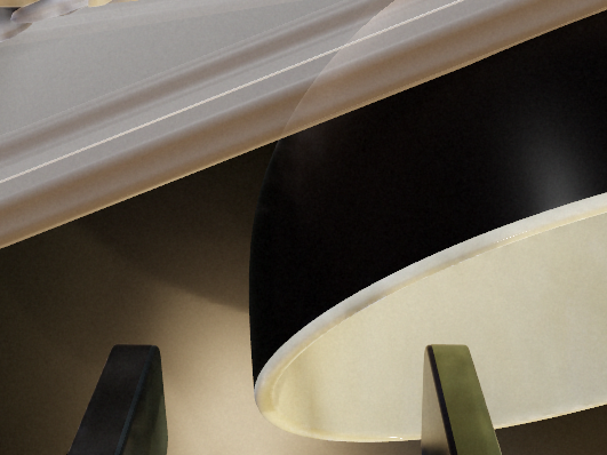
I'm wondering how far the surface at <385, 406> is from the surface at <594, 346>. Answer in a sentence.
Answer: Measured in 3D, the distance from the surface at <594, 346> to the surface at <385, 406> is 2 inches.
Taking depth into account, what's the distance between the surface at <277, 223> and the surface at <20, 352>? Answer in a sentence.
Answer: The surface at <20, 352> lies at a distance from the surface at <277, 223> of about 4 inches.
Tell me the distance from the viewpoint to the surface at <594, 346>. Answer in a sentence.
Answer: The camera is separated from the surface at <594, 346> by 7 inches.
